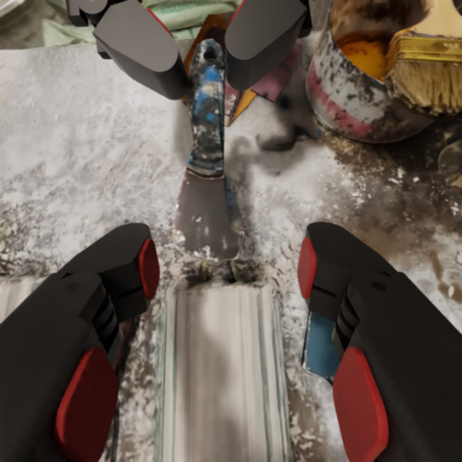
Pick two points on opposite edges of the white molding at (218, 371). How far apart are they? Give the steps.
Real size ~ 12.1 cm
Edge pixels: (158, 371), (282, 371)
Size in pixels = 282 - 158 = 124 px
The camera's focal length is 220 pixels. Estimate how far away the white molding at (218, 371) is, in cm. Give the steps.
Distance = focal length * real size / size in pixels = 220 * 12.1 / 124 = 21.5 cm
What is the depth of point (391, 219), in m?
0.253
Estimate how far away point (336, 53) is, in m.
0.225
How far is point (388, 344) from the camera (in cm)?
7.1
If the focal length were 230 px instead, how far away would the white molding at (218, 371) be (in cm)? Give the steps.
Distance = focal length * real size / size in pixels = 230 * 12.1 / 124 = 22.4 cm
